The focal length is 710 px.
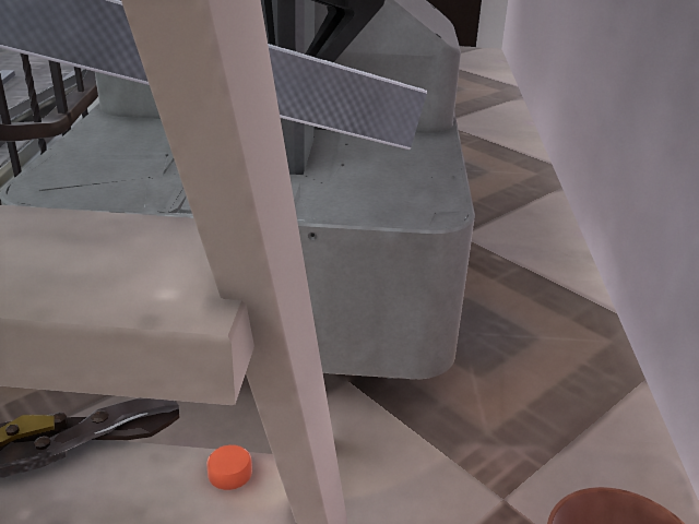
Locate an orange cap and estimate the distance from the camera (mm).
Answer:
(226, 459), 452 mm

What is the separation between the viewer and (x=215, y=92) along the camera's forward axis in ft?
0.580

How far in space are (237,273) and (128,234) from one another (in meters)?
0.074

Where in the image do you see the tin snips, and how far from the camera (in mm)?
(132, 418), 482 mm

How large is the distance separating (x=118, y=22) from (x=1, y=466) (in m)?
0.289

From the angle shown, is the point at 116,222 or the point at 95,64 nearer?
the point at 116,222

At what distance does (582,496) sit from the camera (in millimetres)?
608

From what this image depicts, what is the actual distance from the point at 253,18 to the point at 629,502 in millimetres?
561

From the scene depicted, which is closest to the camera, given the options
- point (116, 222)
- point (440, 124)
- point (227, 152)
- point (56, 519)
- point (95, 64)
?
point (227, 152)

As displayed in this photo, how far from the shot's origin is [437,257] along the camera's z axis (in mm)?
709

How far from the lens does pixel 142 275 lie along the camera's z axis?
25.9cm

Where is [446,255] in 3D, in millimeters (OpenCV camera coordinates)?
(97, -6, 711)

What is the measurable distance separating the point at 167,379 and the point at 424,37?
727 millimetres

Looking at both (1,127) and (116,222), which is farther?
(1,127)

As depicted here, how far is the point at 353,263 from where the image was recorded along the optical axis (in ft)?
2.354

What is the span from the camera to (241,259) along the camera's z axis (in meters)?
0.229

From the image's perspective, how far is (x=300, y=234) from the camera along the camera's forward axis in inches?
27.71

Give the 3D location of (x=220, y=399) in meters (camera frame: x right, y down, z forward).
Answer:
(-0.044, 0.047, 0.242)

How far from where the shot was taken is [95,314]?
237 millimetres
